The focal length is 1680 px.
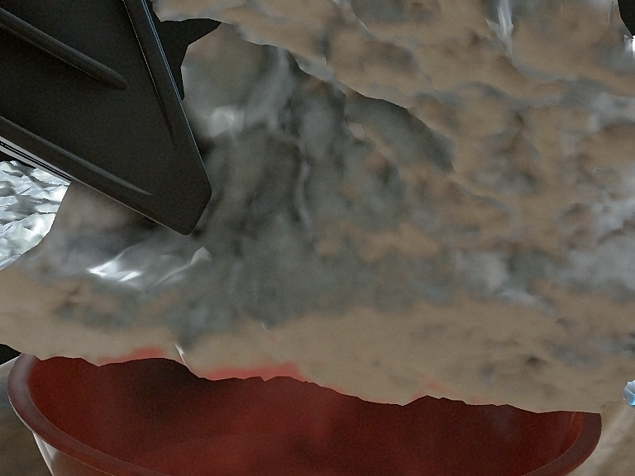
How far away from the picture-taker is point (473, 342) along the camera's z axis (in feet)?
1.19

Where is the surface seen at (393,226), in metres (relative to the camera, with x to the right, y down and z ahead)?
(0.016, -0.002, 0.357)

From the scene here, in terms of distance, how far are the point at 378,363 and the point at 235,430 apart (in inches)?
7.05

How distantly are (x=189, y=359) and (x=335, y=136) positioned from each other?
61 millimetres

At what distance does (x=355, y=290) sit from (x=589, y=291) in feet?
0.16

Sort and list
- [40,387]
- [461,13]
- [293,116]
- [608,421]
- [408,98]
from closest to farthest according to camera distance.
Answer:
[461,13] → [408,98] → [293,116] → [40,387] → [608,421]

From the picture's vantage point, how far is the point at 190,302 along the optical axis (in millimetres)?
381

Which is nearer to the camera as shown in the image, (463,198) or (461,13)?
(461,13)

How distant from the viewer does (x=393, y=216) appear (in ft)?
1.17

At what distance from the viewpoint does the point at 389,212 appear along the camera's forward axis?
1.173 ft

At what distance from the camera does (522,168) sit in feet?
1.15

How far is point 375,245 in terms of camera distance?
14.16 inches

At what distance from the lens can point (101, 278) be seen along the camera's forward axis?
385 mm

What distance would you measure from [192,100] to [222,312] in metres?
0.05

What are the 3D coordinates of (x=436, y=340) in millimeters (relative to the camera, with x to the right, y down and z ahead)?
(26, 22, 361)

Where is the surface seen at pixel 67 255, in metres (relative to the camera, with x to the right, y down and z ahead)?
(-0.058, 0.004, 0.387)

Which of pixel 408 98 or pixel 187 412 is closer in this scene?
pixel 408 98

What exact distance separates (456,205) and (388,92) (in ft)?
0.10

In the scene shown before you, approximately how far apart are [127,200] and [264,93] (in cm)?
4.0

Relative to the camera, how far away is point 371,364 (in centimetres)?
36.7

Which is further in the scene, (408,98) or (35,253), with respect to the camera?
(35,253)

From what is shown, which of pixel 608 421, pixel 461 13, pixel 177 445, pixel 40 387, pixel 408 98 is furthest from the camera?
pixel 608 421

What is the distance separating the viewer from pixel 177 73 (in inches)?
78.93
